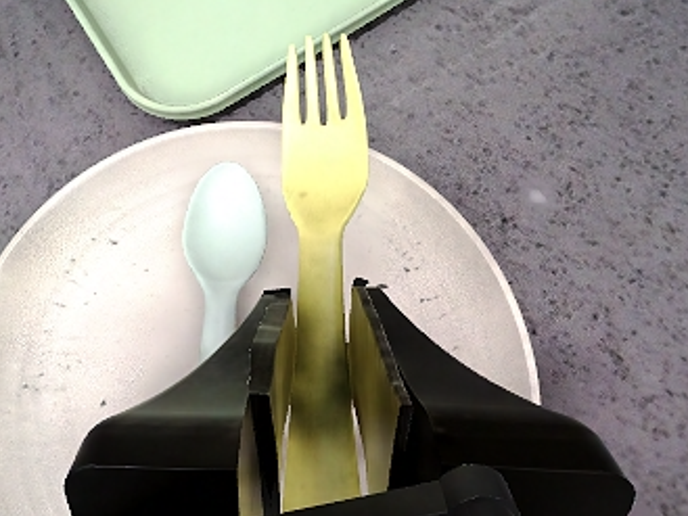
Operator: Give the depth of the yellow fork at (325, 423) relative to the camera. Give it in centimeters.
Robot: Around 11.8 cm.
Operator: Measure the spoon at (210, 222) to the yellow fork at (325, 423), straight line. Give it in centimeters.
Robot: Around 10.2 cm.
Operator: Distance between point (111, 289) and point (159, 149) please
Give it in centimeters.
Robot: Around 6.0 cm.
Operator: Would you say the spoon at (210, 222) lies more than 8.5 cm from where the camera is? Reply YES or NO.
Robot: YES.
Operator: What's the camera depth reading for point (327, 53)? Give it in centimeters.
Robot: Around 13.5 cm.
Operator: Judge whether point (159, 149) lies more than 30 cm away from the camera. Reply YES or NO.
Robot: NO.
